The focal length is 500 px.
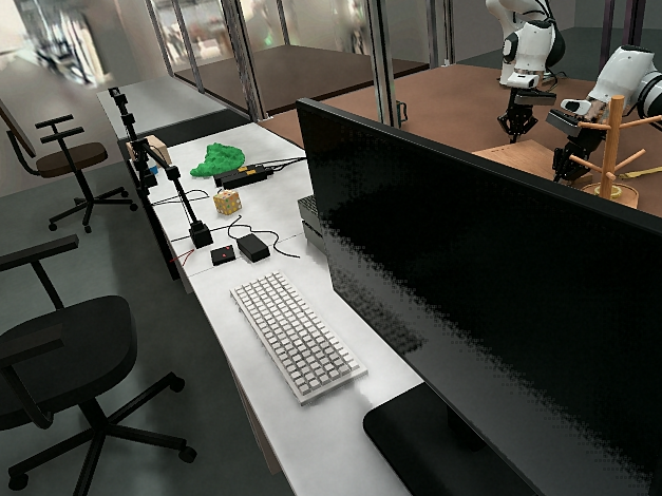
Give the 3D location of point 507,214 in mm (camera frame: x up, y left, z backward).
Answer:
(26, -135, -385)

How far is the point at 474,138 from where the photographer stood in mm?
1752

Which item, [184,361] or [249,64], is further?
[249,64]

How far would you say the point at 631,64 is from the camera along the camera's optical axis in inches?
44.13

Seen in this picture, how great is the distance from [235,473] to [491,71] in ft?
7.11

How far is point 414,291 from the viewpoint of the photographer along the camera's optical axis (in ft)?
1.90

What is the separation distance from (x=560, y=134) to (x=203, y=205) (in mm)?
1200

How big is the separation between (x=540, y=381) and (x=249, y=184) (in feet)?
4.76

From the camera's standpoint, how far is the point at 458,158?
16.55 inches

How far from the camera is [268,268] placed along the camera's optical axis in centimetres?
123.8

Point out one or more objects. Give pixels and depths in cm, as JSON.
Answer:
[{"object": "black rectangular box", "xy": [244, 245], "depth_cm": 130.5}, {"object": "toy block", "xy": [224, 206], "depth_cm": 154.2}, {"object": "keyboard", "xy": [310, 356], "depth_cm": 91.4}, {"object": "wooden cup rack", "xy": [608, 161], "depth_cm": 106.6}]

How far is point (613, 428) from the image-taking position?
14.37 inches

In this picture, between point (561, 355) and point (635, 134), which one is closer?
point (561, 355)

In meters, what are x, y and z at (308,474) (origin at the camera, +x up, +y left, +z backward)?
(-0.325, 0.032, -0.720)

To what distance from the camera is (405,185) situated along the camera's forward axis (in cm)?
50.8

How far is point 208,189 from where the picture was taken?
70.28 inches

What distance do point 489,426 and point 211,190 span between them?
1.43 metres

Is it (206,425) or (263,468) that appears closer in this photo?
(263,468)
